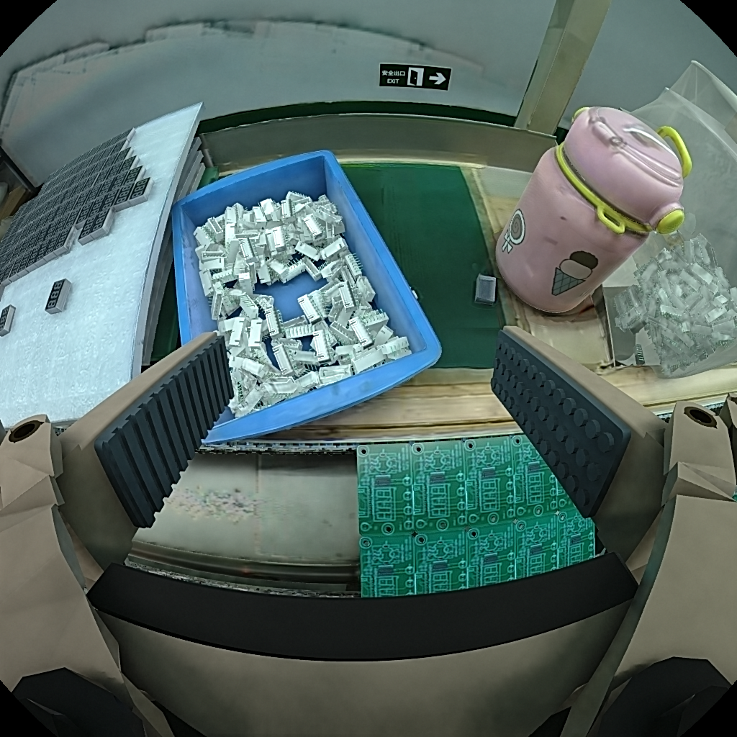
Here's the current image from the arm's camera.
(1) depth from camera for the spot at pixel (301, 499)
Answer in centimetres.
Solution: 31 centimetres.
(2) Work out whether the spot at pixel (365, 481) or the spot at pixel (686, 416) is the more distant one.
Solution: The spot at pixel (365, 481).
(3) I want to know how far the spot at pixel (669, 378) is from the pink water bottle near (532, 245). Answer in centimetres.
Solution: 21 centimetres.
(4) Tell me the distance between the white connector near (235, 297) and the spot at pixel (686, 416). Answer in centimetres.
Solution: 25 centimetres.
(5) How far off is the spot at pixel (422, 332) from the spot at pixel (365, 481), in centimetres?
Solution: 11 centimetres.
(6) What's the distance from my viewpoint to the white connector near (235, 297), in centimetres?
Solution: 22 centimetres.
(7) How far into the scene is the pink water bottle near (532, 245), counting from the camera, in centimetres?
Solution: 19 centimetres.
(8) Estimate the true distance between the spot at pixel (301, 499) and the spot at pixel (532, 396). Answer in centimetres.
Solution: 29 centimetres.
